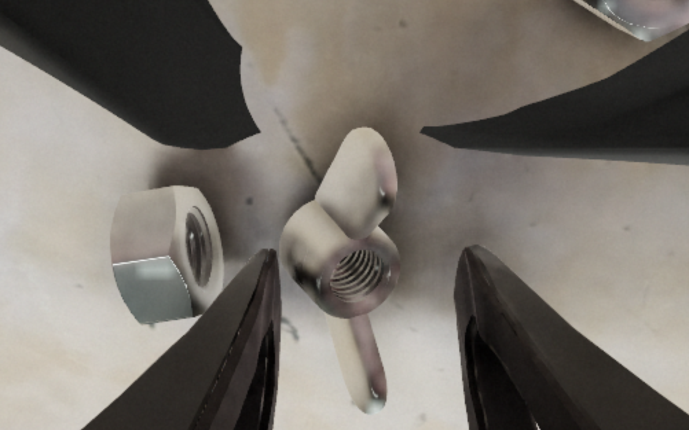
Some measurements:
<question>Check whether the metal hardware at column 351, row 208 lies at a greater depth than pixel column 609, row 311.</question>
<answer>Nope.</answer>
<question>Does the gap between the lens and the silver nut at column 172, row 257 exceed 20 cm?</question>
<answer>Nope.</answer>
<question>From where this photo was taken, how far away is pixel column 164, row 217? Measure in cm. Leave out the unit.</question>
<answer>9.8</answer>
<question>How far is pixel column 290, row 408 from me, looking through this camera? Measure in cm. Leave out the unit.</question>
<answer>14.4</answer>
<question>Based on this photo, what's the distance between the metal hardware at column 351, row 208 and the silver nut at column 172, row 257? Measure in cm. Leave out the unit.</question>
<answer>3.1</answer>
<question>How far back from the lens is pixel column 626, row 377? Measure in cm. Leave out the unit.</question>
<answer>6.8</answer>
